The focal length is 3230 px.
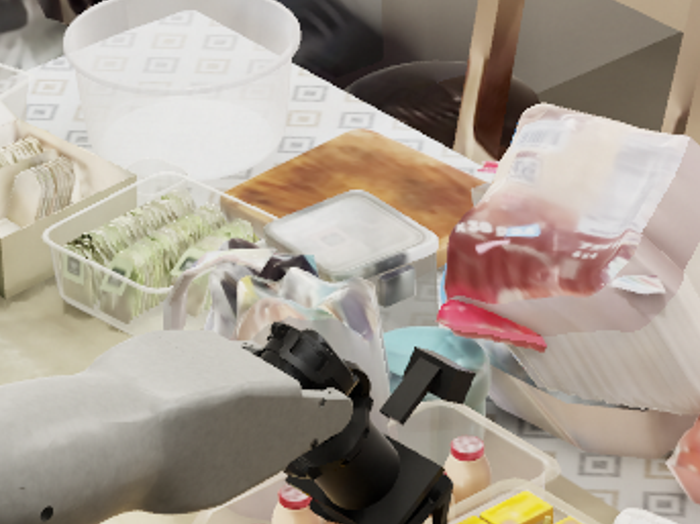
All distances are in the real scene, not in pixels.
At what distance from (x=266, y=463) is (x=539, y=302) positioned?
0.466 m

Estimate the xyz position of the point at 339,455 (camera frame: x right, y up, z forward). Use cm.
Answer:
(-0.7, -13.1, 218.1)

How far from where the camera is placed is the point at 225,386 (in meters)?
2.039

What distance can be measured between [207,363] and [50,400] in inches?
5.42

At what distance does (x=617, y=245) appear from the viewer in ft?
8.211

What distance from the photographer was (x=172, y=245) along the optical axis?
2803 millimetres

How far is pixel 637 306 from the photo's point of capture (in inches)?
97.66

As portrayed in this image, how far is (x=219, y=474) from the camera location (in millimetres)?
2062

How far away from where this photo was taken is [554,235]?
2.533 m

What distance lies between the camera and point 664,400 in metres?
2.527

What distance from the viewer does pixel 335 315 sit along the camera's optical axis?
98.16 inches

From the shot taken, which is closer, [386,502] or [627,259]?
[386,502]

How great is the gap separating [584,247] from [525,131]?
0.135 meters

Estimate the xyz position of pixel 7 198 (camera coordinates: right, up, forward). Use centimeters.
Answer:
(-31.3, 5.8, 293.8)

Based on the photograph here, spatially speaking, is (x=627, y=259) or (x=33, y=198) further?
(x=33, y=198)

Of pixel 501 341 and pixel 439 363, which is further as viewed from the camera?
pixel 501 341

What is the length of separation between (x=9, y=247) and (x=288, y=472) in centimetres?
70.4
